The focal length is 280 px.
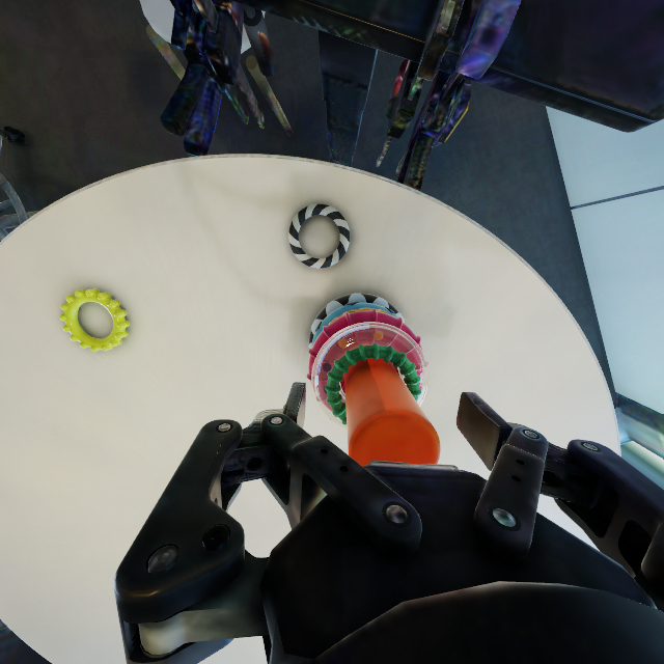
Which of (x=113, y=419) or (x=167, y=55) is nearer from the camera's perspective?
(x=113, y=419)

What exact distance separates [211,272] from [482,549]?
301 mm

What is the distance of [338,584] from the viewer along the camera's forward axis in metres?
0.057

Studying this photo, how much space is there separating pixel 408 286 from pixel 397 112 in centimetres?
16.1

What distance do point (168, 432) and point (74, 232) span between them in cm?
23.9

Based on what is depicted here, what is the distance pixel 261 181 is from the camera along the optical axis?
27.0 centimetres

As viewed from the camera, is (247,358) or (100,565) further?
(100,565)

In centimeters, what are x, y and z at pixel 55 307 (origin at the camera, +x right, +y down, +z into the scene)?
(-30.1, -2.7, 30.5)

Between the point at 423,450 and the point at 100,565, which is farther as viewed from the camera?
the point at 100,565

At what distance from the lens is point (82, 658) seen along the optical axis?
44.7 centimetres

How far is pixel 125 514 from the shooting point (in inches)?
14.71

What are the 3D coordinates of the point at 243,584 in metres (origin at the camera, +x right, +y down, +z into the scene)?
(-0.020, 0.056, 0.061)

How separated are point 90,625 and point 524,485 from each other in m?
0.683

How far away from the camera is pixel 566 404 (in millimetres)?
324

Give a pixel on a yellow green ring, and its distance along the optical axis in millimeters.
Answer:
[72, 299], 291 millimeters

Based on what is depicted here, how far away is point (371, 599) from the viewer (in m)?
0.055

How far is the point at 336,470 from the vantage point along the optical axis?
7.9 centimetres

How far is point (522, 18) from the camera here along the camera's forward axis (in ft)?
0.693
